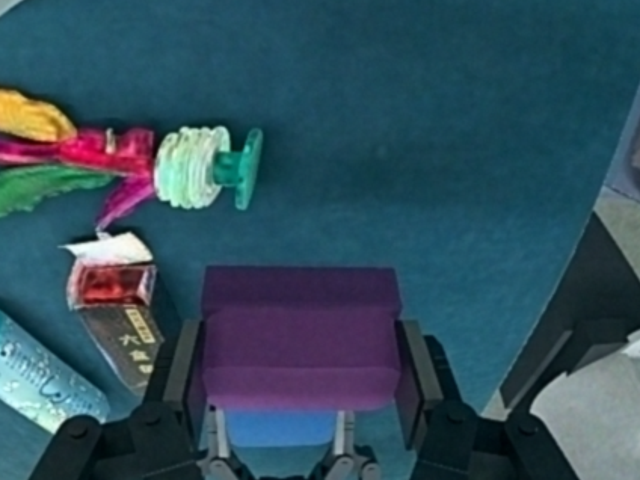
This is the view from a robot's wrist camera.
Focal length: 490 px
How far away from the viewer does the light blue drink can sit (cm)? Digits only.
34.0
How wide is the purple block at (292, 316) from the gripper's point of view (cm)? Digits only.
5.8
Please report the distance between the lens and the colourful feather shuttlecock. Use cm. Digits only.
21.4
